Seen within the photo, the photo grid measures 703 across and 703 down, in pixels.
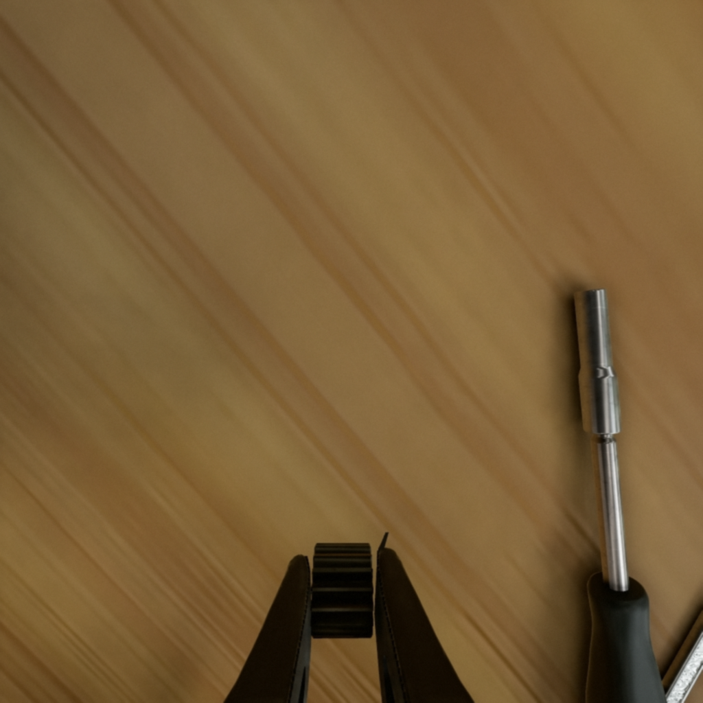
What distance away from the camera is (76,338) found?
0.147m

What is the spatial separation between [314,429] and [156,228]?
3.63 inches

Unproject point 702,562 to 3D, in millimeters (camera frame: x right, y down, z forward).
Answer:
(139, 83, 158)

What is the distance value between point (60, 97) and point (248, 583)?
0.189m

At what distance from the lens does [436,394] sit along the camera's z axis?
0.492 feet

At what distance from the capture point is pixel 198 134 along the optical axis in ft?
0.457

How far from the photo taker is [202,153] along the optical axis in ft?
0.459

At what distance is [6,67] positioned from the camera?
0.448 feet

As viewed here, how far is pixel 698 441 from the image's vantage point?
15.3cm

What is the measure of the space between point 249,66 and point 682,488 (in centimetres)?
22.2

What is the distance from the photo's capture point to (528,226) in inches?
5.65

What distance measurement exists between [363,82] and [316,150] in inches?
1.09

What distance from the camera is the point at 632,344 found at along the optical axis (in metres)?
0.148

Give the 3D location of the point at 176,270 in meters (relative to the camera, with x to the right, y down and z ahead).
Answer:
(-0.063, -0.029, 0.144)
